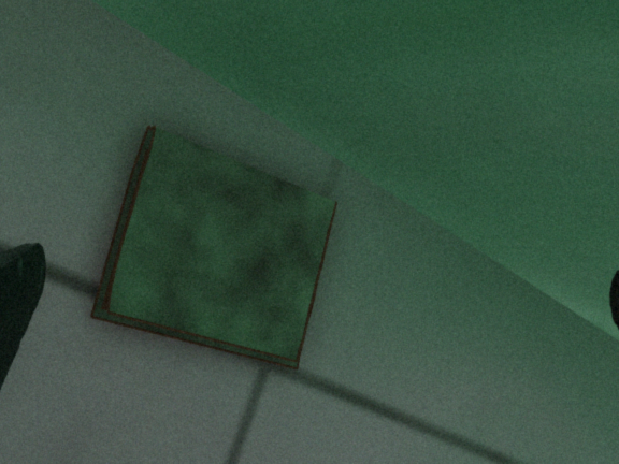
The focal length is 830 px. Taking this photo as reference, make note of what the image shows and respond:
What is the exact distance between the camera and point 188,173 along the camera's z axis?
21.8 centimetres

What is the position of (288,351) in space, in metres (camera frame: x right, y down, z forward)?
(-0.006, 0.034, 0.238)

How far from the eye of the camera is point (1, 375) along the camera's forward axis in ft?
0.35

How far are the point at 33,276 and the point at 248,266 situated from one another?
0.370ft

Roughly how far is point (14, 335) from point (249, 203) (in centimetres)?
12.2

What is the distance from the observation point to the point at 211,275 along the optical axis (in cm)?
22.3

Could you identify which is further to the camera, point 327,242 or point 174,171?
point 327,242

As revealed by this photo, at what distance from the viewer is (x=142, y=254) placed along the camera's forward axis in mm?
210

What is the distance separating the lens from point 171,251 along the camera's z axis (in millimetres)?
215

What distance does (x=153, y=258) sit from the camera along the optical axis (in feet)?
0.70

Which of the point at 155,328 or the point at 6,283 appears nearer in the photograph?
the point at 6,283

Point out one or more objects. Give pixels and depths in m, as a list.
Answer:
- folded green sheet [209,236]: 0.222 m

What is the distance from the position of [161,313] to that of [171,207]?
0.090 feet

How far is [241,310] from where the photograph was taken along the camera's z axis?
9.02 inches

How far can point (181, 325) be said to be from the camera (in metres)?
0.22

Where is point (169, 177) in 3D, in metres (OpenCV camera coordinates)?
(-0.036, -0.014, 0.214)

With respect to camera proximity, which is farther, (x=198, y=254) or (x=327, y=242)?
(x=327, y=242)
